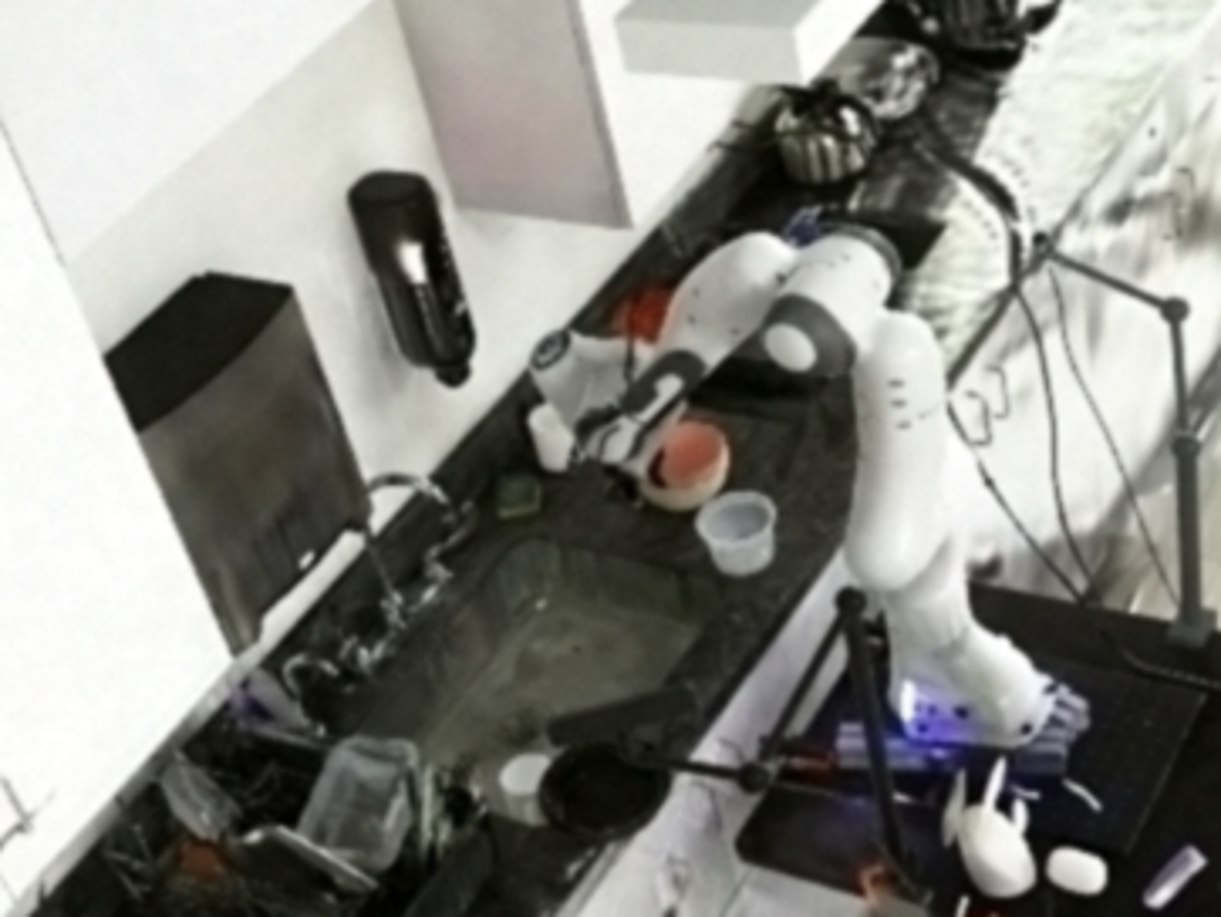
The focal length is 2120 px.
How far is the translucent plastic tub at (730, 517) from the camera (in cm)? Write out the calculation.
Physical size ≈ 12.8 cm
Edges: (725, 495), (762, 569)
Apparent size = √((762 - 725)² + (569 - 495)²) = 83 px
Depth = focal length · physical size / apparent size = 2120 · 12.8 / 83 = 326.9 cm
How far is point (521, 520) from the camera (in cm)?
339.2
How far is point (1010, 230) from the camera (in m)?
3.630
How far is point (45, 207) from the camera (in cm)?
219.6
